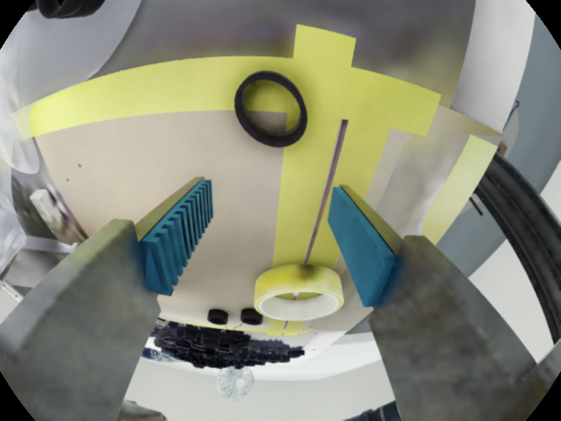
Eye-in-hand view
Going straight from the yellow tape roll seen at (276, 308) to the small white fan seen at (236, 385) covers 0.822 metres.
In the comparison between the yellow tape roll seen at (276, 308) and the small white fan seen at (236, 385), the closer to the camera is the yellow tape roll.
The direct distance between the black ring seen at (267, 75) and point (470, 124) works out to 0.122 metres.
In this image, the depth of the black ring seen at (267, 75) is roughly 0.076 metres.
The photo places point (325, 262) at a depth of 0.188 metres.
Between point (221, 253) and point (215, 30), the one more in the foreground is point (215, 30).
